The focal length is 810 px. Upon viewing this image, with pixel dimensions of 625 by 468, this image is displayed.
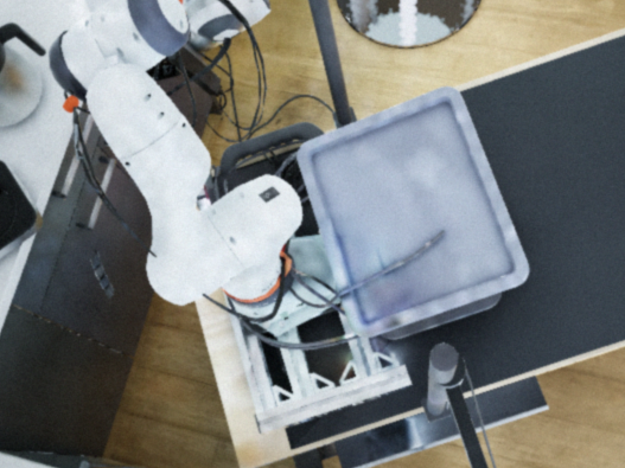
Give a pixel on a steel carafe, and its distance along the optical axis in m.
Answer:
(4, 89), 1.534 m

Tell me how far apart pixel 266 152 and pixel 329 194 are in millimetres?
294

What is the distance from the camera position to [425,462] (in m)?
2.220

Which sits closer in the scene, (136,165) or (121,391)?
(136,165)

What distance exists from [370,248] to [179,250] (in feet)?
1.186

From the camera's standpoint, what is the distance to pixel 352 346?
1.494 metres

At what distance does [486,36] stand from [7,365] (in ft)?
5.778

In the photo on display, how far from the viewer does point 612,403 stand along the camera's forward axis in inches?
86.91

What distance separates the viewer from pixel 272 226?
3.865 ft

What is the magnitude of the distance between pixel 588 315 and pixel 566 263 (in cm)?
10.6

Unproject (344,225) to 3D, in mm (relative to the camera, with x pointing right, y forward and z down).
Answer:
(55, 1393, -14)

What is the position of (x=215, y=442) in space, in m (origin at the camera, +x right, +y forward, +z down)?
(-0.278, 2.304, 0.597)

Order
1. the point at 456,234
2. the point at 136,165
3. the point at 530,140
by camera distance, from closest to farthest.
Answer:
the point at 136,165 → the point at 456,234 → the point at 530,140

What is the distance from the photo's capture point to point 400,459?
223.1cm

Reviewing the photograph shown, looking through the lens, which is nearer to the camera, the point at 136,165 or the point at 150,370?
the point at 136,165

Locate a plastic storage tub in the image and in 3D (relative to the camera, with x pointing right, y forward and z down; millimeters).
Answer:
(413,171), at (173, 1382, -108)

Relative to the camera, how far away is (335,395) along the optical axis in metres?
1.473

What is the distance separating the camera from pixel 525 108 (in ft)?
5.327

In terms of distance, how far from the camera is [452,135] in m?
1.377
